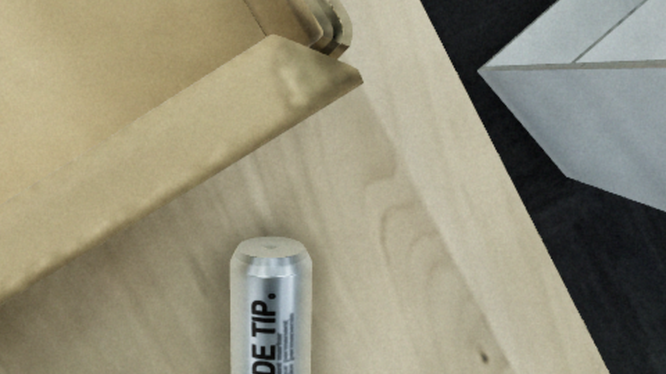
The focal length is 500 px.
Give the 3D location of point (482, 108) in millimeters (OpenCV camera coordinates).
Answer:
(288, -163, 1041)

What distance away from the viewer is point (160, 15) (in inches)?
4.62

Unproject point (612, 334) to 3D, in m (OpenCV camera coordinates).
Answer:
(0.587, 0.310, 1.188)

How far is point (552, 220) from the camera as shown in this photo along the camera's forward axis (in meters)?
1.113

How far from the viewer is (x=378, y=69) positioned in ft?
0.432

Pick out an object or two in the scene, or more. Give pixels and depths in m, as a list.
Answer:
- silver cylinder (264,341): 0.122 m

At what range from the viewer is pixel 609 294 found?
116.6 centimetres

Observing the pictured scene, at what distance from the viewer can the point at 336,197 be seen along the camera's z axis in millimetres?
138

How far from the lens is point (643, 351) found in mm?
1205

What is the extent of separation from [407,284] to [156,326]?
0.072 m

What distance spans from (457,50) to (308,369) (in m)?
0.964

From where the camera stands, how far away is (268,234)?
138 mm

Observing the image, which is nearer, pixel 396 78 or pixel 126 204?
pixel 126 204

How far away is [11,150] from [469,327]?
13.4 centimetres

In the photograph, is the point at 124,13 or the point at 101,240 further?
the point at 124,13

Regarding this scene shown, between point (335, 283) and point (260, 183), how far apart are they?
35mm

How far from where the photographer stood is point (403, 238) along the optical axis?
0.143 meters
